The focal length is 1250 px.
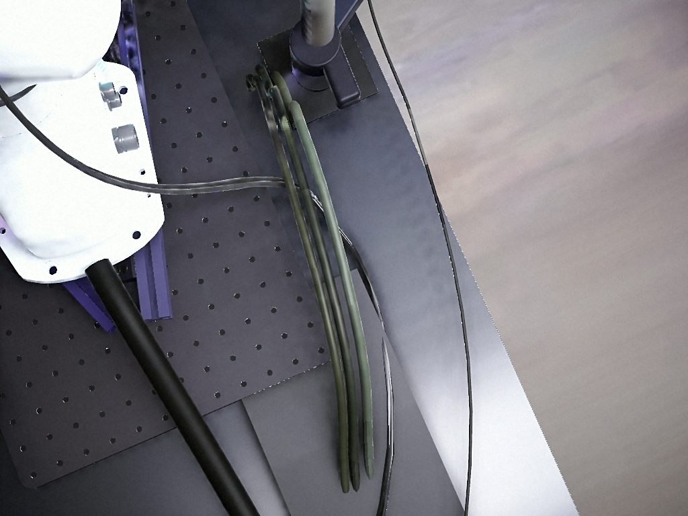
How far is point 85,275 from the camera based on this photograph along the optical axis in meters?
1.111

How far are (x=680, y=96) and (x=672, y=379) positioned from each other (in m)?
0.474

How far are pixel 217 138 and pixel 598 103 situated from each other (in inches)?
43.05

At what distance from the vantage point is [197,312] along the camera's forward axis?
1.140 metres

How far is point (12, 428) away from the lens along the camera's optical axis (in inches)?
44.23

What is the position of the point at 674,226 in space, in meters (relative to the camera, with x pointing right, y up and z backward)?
(0.548, 0.052, -2.073)

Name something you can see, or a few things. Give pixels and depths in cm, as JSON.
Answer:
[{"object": "green cord", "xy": [322, 306], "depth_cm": 107.8}]

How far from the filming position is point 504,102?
209.8 cm

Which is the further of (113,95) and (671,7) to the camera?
(671,7)

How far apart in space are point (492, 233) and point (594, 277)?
0.602ft

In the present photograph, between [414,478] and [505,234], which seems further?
[505,234]

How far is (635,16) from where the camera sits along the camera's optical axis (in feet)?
6.956

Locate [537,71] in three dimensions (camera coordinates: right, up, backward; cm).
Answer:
(32.6, 31.3, -210.5)

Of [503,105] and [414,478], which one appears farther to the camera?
[503,105]

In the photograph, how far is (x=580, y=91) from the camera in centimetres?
210.2

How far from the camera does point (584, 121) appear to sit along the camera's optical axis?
6.873 ft

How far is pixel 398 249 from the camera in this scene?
1.164 m

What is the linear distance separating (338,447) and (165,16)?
0.433 m
